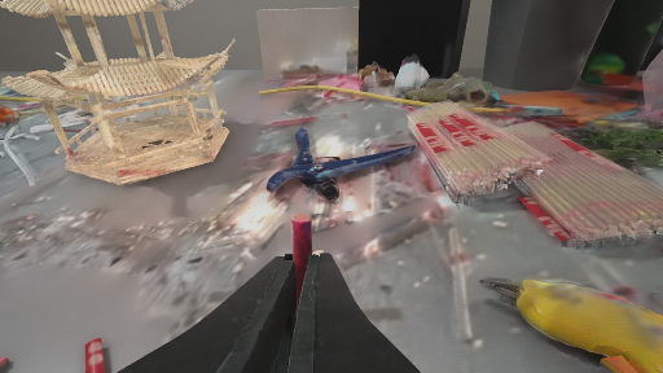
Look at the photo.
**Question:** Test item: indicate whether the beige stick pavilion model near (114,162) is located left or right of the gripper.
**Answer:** Going by the photo, left.

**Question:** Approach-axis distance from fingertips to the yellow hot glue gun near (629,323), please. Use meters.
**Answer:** About 0.052 metres.

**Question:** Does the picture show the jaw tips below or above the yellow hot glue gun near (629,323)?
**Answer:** The jaw tips appear above the yellow hot glue gun near (629,323) in the picture.

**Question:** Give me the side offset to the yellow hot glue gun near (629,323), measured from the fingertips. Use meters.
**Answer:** 0.163 metres to the right, more or less.

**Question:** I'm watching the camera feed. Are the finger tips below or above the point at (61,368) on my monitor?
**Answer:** In the image, the finger tips are above the point at (61,368).

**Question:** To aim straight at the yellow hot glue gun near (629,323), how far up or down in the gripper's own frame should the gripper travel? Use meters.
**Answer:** 0.079 metres down relative to the gripper axis.

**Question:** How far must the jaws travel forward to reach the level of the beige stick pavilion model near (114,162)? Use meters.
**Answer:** Still 0.247 metres.

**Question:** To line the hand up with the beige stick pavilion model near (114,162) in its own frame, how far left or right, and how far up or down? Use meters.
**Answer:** The gripper should go 0.226 metres to the left and 0.066 metres down.

